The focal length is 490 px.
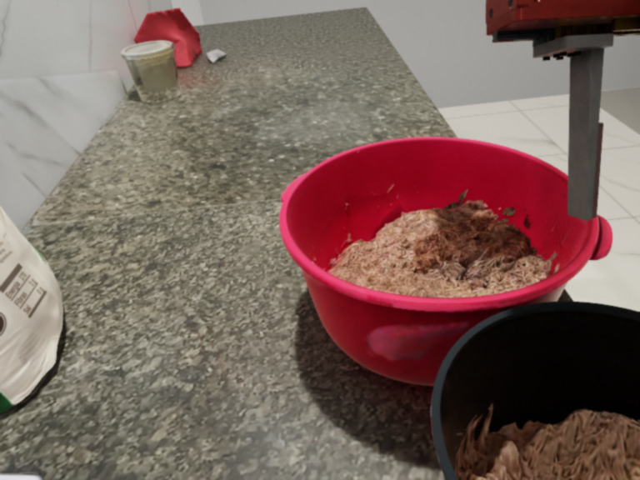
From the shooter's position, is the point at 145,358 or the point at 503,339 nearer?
the point at 503,339

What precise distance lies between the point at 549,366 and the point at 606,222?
0.510 feet

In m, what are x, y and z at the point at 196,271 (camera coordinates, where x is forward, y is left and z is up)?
(0.683, 0.172, -0.043)

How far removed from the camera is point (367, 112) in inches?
42.84

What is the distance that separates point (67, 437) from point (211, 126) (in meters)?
0.772

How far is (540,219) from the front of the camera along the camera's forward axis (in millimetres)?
533

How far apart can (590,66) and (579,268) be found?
178 millimetres

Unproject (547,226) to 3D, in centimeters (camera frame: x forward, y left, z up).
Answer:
(52.1, -24.2, 1.5)

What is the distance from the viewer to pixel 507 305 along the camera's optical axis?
363mm

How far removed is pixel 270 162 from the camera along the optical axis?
0.933m

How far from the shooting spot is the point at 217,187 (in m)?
0.875

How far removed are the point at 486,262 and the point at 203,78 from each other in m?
1.133

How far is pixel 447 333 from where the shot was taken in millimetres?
396

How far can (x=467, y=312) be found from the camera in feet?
1.232

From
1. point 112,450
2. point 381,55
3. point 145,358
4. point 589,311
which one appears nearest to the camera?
point 589,311

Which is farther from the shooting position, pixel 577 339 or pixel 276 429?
pixel 276 429

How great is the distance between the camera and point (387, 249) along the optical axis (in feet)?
1.795
